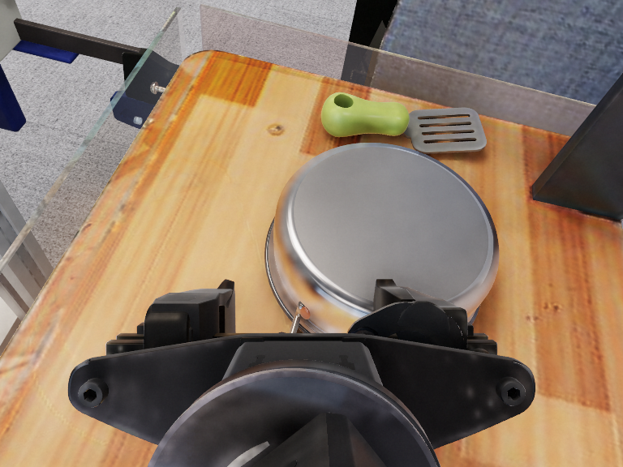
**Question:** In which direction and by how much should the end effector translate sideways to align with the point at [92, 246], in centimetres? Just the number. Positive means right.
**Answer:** -9.1

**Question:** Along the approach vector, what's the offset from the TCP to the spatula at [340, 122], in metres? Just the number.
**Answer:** 0.085

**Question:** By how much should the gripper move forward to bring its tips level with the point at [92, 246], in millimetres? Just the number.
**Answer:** 37

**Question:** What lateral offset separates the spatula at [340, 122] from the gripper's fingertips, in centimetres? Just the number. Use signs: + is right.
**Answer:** 1.7

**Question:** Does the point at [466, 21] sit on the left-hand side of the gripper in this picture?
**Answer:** No.

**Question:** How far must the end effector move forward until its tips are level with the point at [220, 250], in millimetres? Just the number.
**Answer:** 44

